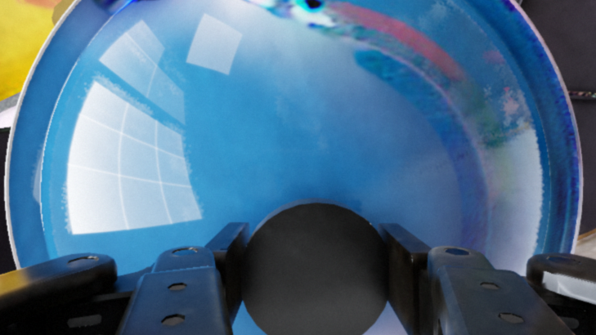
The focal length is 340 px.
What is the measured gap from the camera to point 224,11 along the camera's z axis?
0.156 meters

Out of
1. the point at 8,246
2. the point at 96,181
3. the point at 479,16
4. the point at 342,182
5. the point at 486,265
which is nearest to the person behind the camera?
the point at 486,265

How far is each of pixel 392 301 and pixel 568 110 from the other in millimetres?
176

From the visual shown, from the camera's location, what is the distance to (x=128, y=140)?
0.497 ft

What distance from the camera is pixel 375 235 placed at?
0.101 meters

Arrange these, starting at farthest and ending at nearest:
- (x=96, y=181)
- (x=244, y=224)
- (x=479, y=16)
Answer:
(x=479, y=16), (x=96, y=181), (x=244, y=224)

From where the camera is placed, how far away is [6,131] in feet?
0.888

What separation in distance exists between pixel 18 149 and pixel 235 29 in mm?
142

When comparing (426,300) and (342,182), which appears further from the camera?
(342,182)

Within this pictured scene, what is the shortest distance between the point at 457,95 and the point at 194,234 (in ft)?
0.431

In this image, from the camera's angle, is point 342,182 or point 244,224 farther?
point 342,182

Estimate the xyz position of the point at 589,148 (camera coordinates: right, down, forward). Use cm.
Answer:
(30.3, -2.0, 35.1)

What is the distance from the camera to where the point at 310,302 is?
10.0 centimetres

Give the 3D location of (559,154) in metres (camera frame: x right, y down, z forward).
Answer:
(0.154, -0.008, 0.199)

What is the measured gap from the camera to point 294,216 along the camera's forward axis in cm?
9.9

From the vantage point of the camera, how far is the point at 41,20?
2.385 feet

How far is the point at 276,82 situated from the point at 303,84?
1.1 cm

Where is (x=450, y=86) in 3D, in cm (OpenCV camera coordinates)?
(7.0, -3.7, 15.5)

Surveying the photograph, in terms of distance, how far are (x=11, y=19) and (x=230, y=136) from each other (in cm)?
87.6

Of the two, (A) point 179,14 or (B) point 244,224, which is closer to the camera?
(B) point 244,224

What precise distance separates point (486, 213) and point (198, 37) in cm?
15.4

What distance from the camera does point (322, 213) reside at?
0.326 ft

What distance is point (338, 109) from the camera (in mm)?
138
